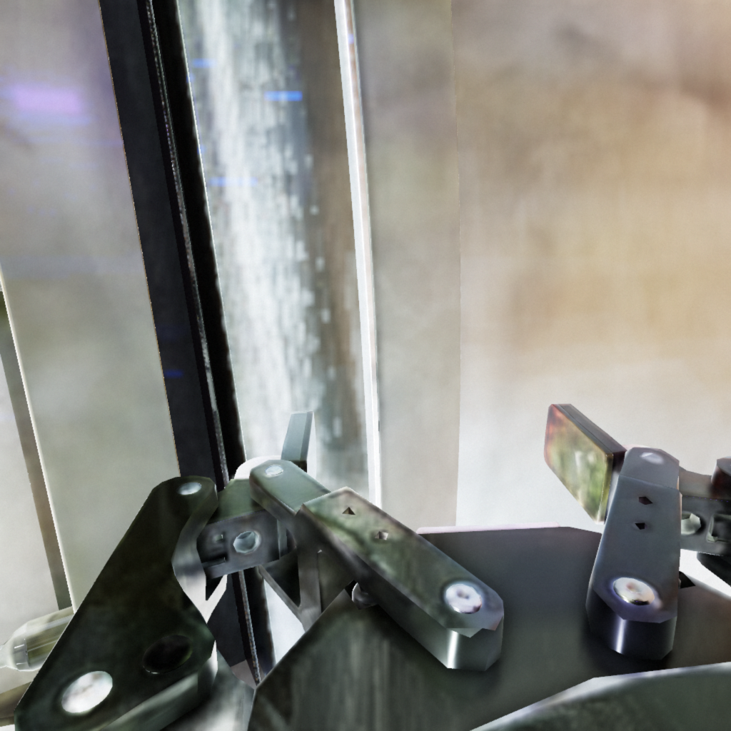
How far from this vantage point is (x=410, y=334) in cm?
16.1

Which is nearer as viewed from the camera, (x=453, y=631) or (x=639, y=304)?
(x=453, y=631)

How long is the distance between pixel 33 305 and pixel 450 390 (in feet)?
0.452

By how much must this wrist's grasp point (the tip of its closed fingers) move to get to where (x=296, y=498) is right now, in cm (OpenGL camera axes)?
(-3.6, -0.7, 7.1)

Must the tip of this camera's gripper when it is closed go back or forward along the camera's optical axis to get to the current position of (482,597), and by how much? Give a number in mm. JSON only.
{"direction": "back", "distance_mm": 102}

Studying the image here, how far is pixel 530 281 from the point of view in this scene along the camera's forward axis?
25.3 cm

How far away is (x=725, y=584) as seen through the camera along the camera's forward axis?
0.413 m

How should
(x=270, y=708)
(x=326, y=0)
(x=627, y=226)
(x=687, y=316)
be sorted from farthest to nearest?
(x=687, y=316), (x=627, y=226), (x=326, y=0), (x=270, y=708)

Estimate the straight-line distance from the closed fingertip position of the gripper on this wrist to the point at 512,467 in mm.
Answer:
113

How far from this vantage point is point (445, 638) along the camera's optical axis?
0.063 meters

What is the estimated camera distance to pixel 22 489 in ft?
2.224

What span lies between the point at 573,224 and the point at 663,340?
0.378ft

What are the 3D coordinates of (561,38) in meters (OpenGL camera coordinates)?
(0.102, 0.170, -0.247)

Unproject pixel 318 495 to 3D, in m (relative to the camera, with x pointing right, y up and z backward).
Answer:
(-0.010, -0.028, -0.101)

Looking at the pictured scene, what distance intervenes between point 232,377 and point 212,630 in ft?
0.481

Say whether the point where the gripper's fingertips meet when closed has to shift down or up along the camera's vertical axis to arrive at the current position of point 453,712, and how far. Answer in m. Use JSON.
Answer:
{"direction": "down", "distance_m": 0.023}

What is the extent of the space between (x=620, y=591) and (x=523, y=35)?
0.260m

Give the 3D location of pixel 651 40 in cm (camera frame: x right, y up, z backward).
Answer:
(16.9, 19.2, -28.1)

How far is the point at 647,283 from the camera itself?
0.990ft

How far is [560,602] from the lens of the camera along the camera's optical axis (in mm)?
76

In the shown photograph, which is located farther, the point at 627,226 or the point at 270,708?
the point at 627,226

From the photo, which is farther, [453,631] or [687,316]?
[687,316]

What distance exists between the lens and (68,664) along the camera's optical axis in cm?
6.3

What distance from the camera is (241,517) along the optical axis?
10.5 centimetres

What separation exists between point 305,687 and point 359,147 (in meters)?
0.133

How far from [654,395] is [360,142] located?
276mm

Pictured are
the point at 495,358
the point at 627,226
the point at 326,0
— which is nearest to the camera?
the point at 326,0
